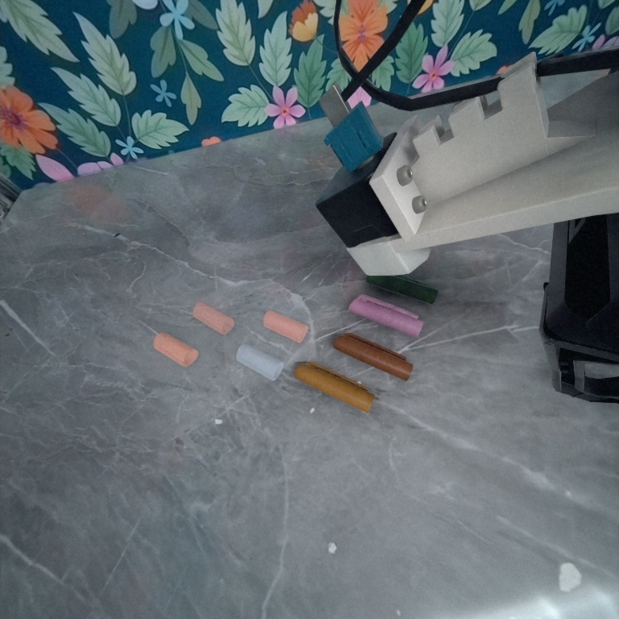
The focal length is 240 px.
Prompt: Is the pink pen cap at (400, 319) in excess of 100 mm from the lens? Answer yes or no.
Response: Yes.

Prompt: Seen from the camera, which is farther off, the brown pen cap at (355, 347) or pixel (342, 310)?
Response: pixel (342, 310)

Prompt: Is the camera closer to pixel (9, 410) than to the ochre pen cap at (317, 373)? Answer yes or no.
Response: No.

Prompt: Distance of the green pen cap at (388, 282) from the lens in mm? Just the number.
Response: 204

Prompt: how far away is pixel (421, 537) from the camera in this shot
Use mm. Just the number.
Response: 136

